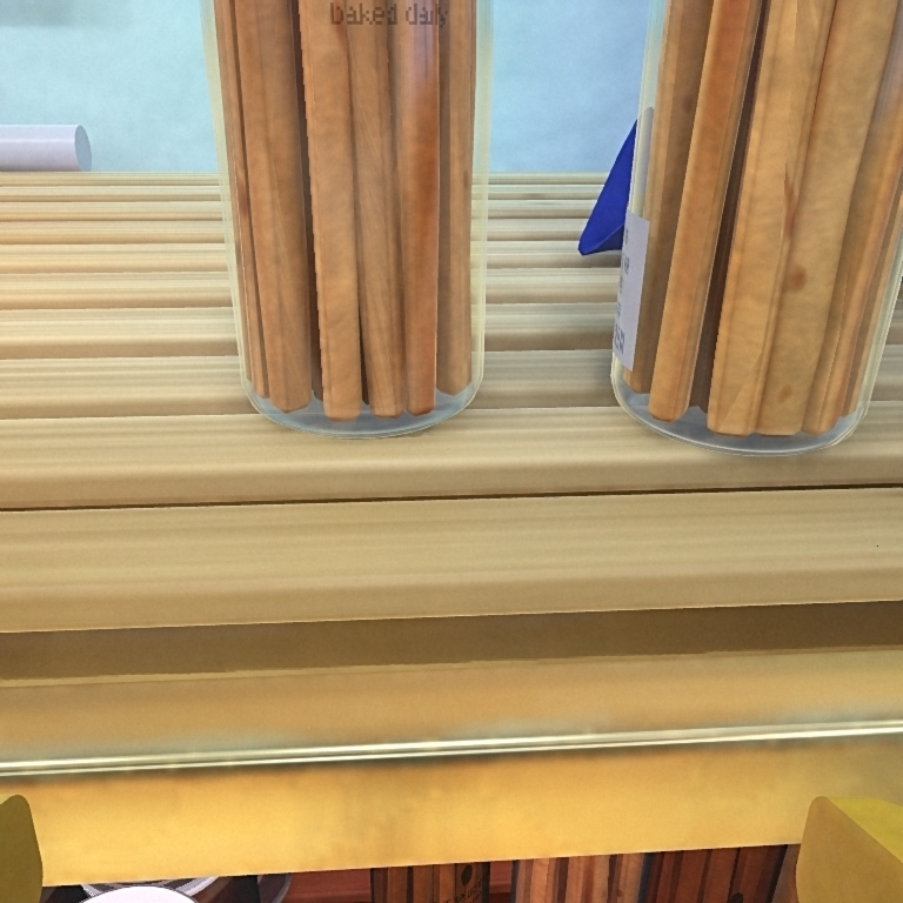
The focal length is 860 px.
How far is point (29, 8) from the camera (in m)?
0.440
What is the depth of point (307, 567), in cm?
13.4
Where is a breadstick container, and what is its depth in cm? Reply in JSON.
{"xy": [349, 278], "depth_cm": 15.3}
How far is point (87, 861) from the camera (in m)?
0.130
